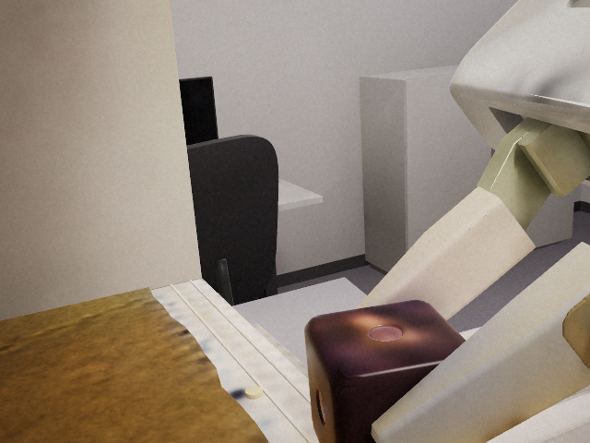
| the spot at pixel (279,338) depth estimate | 132.7 cm |
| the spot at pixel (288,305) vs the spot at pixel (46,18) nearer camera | the spot at pixel (46,18) |
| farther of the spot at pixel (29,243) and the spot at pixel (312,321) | the spot at pixel (29,243) |
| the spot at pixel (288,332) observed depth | 134.8 cm |
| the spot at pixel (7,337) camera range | 40.2 cm |
